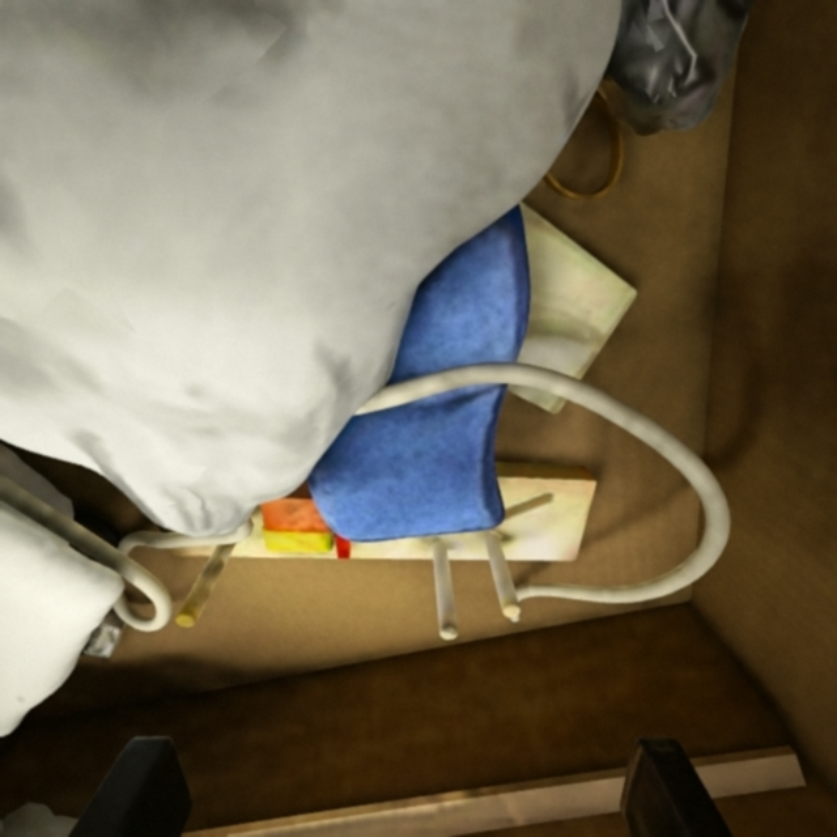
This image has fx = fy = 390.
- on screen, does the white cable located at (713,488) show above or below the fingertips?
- above
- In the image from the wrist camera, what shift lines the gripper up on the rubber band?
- 0.07 m to the right, 0.13 m up
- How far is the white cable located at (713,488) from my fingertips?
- 0.10 m
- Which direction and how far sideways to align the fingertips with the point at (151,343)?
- 0.05 m to the left
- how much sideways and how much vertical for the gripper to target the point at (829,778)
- 0.17 m to the right, 0.10 m down
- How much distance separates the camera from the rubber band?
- 0.13 m
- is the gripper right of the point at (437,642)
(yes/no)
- no
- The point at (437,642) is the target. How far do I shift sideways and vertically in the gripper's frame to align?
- 0.01 m to the right, 0.13 m down
